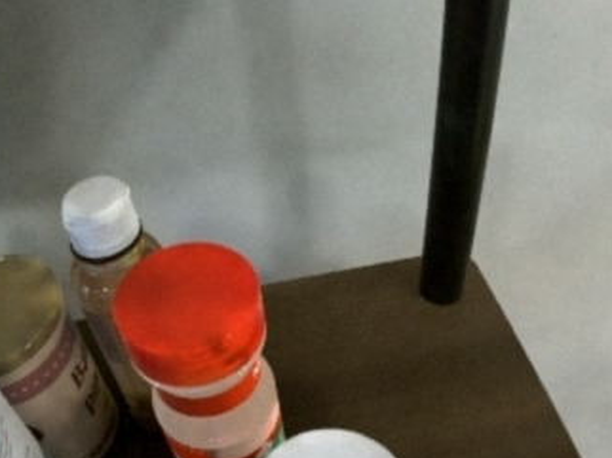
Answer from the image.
The camera is separated from the point at (x=27, y=132) by 15.5 in.
Relative to the camera, the spice bottle at (x=238, y=438) sits at a depth of 8.8 in.
The spice bottle at (x=238, y=438) and the point at (x=401, y=208) are 12.4 in apart.
